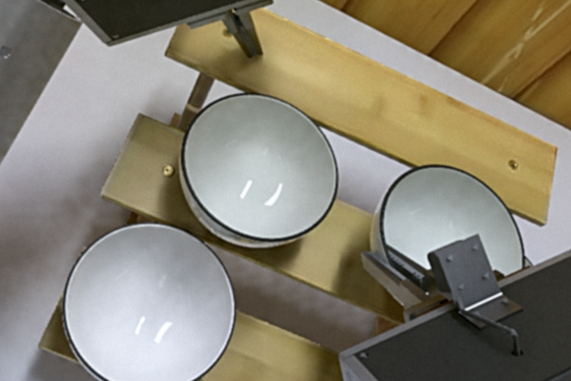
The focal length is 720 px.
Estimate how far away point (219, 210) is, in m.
0.529
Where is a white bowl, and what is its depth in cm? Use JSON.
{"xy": [159, 305], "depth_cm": 53.4}
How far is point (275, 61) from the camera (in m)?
0.565
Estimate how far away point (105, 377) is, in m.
0.450
